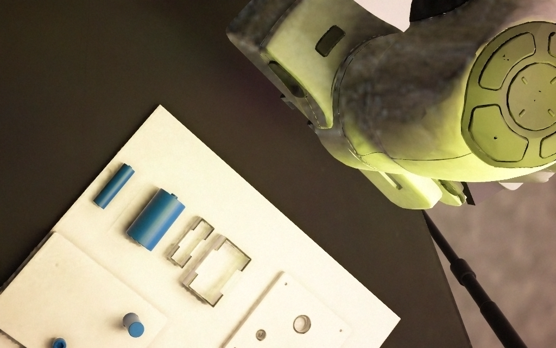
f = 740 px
How far off is the large blue cylinder near <155, 210> from whoever took this picture?
I'd estimate 75.1 cm.
How far off is pixel <292, 229> from whoever took this picture?
I'd estimate 83.5 cm.
How far off is the thin blue cylinder near <106, 193> from whoever took this picture?
I'd estimate 74.8 cm.
